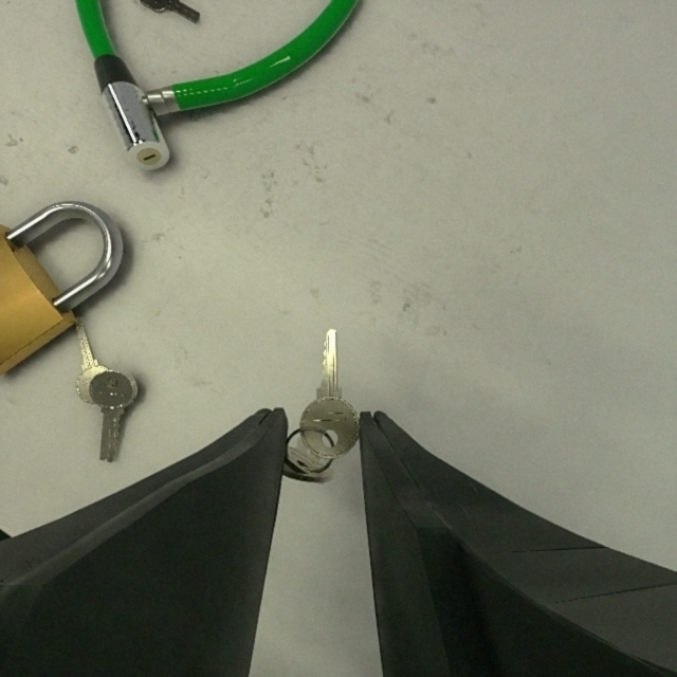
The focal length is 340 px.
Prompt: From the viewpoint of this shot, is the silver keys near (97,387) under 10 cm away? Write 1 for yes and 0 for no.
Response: 0

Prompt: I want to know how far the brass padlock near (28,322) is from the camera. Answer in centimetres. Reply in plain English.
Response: From where the picture was taken, the brass padlock near (28,322) is about 18.0 cm away.

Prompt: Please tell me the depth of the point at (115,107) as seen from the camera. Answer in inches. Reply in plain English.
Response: The point at (115,107) lies at roughly 7.4 in from the camera.

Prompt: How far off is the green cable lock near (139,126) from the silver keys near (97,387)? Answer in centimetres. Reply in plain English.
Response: The actual distance between the silver keys near (97,387) and the green cable lock near (139,126) is close to 14.2 cm.

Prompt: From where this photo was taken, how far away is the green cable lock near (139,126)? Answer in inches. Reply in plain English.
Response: Relative to the camera, the green cable lock near (139,126) sits at a depth of 7.3 in.

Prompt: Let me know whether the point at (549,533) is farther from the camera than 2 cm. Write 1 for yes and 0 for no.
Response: 1

